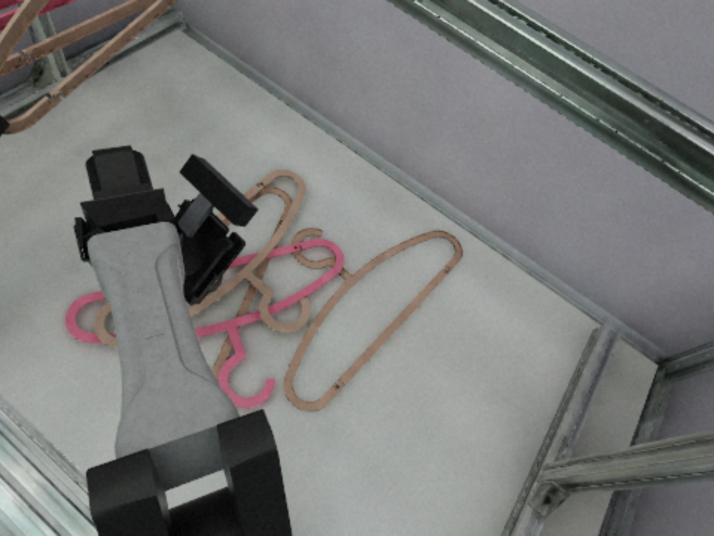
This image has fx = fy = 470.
1. How far would I have to move to get from the surface at x=197, y=109 to the beige hanger at x=278, y=235 in a straight line? (Unit: centimeters) Number only.
32.6
2. How far would I have to move to get from the surface at x=149, y=283 to the metal hanging rail at x=592, y=78 in a straight line? (Unit: centimeters) Number only.
30.5
3. How far would I have to move to get from the pink hanger at x=259, y=398 to the surface at x=568, y=332 in a straight line? (Unit: centimeters) Number only.
54.2
